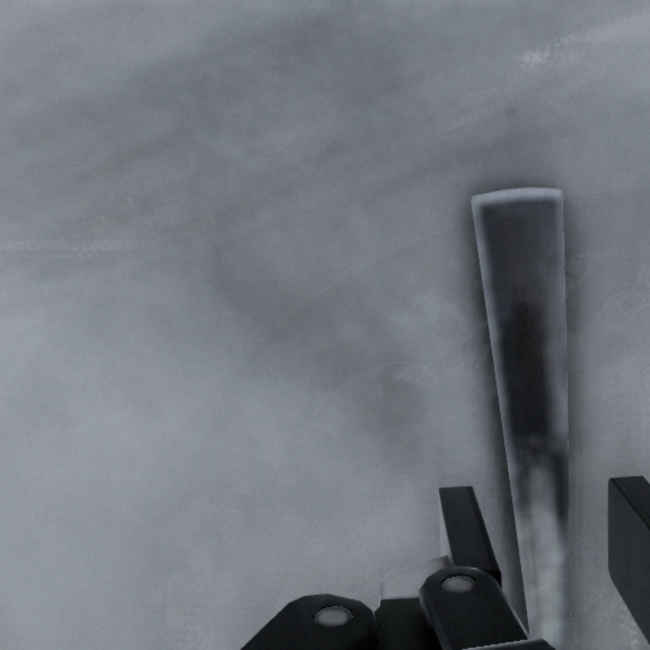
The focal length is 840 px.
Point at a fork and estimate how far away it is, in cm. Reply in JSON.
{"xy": [525, 266], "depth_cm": 17.9}
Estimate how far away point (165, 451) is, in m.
0.185
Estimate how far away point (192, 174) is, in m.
0.172
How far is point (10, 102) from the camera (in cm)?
15.1
